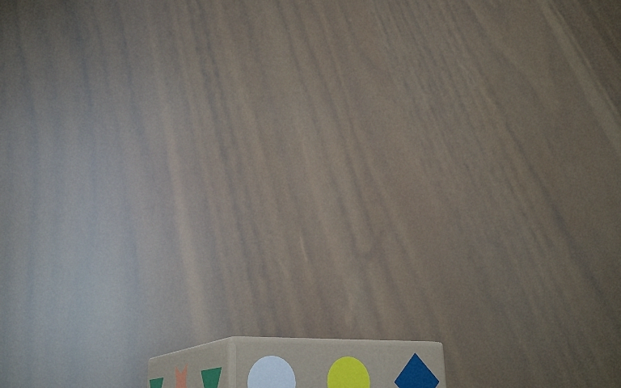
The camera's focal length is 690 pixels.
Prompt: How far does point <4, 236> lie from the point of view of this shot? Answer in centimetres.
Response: 22.3 cm

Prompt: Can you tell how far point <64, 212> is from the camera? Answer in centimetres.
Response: 23.0 cm

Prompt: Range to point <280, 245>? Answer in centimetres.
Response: 23.4 cm

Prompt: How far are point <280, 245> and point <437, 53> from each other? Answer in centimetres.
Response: 11.4 cm

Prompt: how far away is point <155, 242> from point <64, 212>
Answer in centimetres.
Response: 3.2 cm

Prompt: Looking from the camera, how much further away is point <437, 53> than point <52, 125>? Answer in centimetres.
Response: 4.2 cm

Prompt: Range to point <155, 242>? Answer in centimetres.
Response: 22.9 cm

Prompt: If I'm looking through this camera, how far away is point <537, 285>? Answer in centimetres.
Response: 23.9 cm

